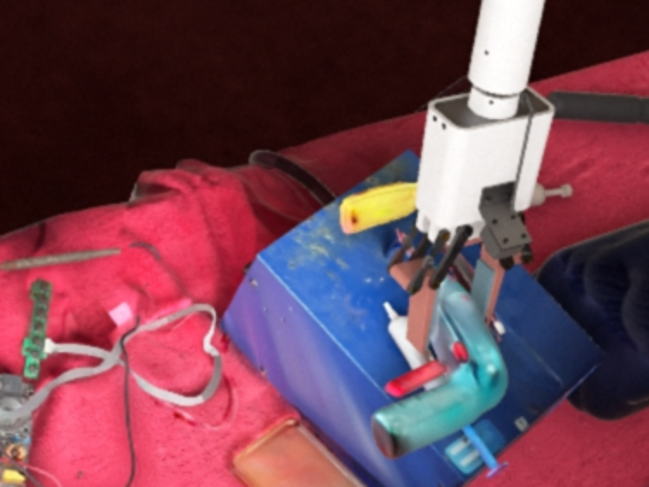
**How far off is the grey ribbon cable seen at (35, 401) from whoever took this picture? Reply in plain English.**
Approximately 1.26 meters.

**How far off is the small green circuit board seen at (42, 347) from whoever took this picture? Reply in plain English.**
Approximately 1.29 meters.

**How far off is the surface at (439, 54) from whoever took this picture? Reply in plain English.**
Approximately 2.63 meters.

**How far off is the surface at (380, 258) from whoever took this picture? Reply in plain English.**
Approximately 1.28 meters.

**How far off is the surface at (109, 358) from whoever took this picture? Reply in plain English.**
Approximately 1.30 meters.

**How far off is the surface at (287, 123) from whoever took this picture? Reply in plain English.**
Approximately 2.45 meters.

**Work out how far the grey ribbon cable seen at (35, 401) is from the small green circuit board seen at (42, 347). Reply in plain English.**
I get 0.05 meters.

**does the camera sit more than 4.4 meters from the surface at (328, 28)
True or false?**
false

